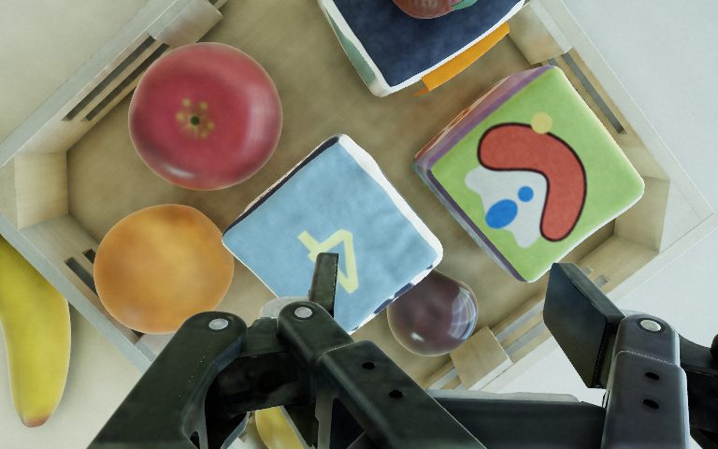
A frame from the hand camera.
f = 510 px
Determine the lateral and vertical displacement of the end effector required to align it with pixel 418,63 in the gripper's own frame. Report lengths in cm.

0.1 cm left, 6.6 cm up

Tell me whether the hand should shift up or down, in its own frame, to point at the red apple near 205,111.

Up

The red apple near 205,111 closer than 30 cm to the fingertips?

Yep

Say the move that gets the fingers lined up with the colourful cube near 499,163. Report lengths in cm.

3.8 cm right, 2.2 cm up

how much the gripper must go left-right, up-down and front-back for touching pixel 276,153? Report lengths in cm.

7.9 cm left, 1.0 cm up, 15.5 cm forward

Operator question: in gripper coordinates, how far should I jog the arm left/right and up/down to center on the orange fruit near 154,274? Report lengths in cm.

12.9 cm left, 3.4 cm down

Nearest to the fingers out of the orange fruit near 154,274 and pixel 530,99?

Pixel 530,99

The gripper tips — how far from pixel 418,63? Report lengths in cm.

About 10.7 cm

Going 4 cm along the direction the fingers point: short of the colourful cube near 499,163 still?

Yep

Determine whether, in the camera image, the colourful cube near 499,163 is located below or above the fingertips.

Above

